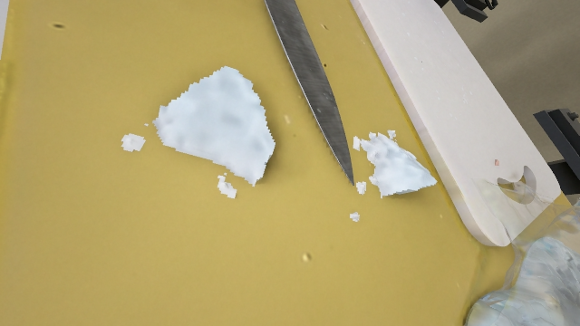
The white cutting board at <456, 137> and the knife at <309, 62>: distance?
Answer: 139 mm
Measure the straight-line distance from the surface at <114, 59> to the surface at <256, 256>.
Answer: 104 mm
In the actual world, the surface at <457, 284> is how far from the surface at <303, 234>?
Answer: 103 mm
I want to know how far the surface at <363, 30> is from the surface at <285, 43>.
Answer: 108 mm
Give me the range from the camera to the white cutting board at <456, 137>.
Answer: 148 mm
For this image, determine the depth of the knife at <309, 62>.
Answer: 117 mm
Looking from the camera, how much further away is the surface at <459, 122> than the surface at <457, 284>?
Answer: 56 mm
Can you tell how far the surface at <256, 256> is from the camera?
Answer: 70 mm
